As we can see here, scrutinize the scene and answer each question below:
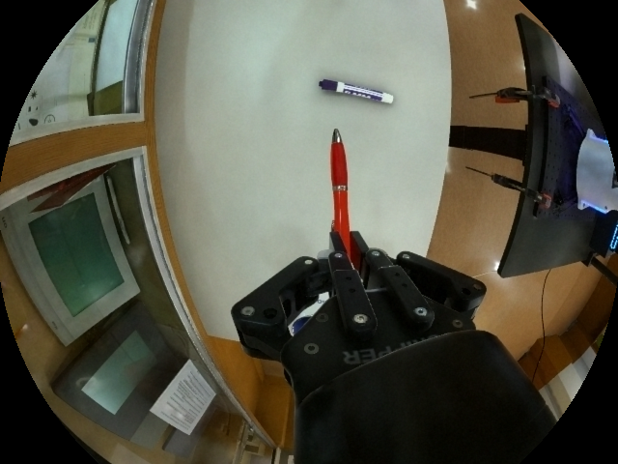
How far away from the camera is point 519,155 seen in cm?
30.7

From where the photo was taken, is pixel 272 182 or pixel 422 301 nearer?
pixel 422 301

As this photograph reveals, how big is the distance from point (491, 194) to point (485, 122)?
47.7 centimetres

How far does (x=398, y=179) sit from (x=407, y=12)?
1.097ft

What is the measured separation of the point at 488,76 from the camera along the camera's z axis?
2.413 feet

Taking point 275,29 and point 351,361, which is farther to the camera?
point 275,29

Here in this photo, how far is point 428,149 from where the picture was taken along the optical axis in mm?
325

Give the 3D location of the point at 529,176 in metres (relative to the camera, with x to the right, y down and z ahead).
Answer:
(0.425, -0.107, 0.248)

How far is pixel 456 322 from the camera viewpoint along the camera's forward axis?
71 millimetres

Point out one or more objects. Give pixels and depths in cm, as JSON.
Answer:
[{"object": "red pen", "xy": [341, 189], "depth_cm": 16.6}]

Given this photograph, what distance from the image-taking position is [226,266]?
0.458 metres

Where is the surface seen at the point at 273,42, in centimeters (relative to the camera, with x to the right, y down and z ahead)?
(-6.0, -32.2, 26.2)

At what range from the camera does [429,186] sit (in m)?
0.353

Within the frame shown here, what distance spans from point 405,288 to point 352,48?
0.373m

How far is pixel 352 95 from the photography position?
0.299 m

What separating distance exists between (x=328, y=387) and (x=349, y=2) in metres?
0.475

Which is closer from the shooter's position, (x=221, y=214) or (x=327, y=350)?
(x=327, y=350)

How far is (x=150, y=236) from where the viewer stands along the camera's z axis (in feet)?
0.960
